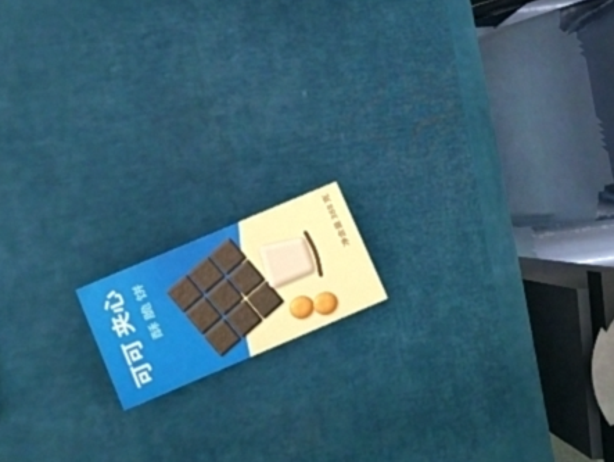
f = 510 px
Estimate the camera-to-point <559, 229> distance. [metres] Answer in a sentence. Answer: The estimated depth of point <559, 229> from the camera is 0.840 metres.
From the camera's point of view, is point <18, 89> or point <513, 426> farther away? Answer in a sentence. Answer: For point <513, 426> versus point <18, 89>, the deeper object is point <513, 426>.
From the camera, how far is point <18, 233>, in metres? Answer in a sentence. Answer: Measured from the camera, point <18, 233> is 0.400 metres away.
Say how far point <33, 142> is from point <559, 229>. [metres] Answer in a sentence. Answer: Measured in 3D, the distance from point <33, 142> to point <559, 229> is 0.755 metres.
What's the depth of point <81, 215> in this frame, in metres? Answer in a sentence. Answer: From the viewpoint of this photo, point <81, 215> is 0.407 metres away.
